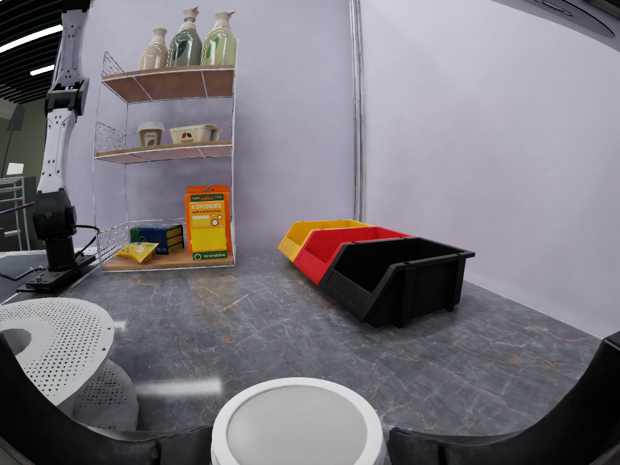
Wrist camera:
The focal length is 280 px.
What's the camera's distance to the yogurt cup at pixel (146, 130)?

553 millimeters

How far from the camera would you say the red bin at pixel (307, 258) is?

459 millimeters

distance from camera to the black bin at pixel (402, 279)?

290 millimeters

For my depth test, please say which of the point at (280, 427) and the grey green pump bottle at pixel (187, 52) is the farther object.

the grey green pump bottle at pixel (187, 52)

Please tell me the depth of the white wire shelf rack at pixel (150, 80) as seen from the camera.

468 millimeters

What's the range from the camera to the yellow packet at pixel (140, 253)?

504 millimeters

